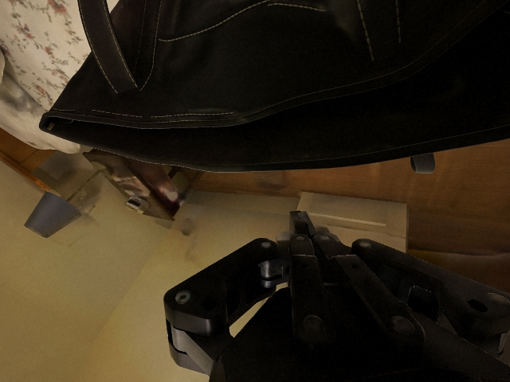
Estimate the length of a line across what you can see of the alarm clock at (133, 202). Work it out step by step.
Physical span: about 13.8 cm
Edges: (126, 200), (146, 208)
Apparent span = sqrt((146 - 126)^2 + (208 - 200)^2) = 22 px
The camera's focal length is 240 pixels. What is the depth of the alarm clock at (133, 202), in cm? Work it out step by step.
Depth = focal length * physical span / apparent span = 240 * 13.8 / 22 = 150.5 cm
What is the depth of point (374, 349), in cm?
6.8
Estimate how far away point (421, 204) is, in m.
1.553
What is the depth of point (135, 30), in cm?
26.6
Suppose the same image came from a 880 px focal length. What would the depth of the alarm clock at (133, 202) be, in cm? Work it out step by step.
Depth = focal length * physical span / apparent span = 880 * 13.8 / 22 = 552.0 cm
